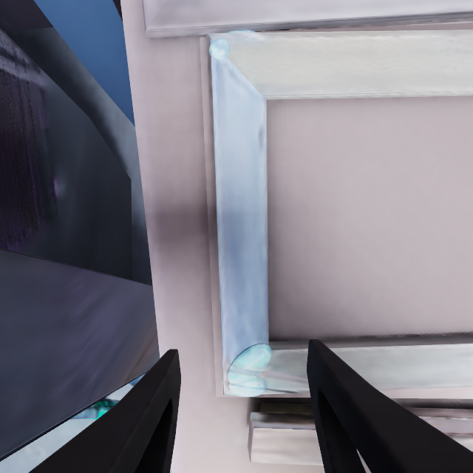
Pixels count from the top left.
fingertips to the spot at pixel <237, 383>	4 inches
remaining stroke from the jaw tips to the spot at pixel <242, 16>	4 inches
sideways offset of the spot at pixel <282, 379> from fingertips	1 inch right
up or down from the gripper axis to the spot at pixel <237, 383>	down
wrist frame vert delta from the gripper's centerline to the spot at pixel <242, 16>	5 inches up
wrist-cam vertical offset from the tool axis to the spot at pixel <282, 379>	3 inches down
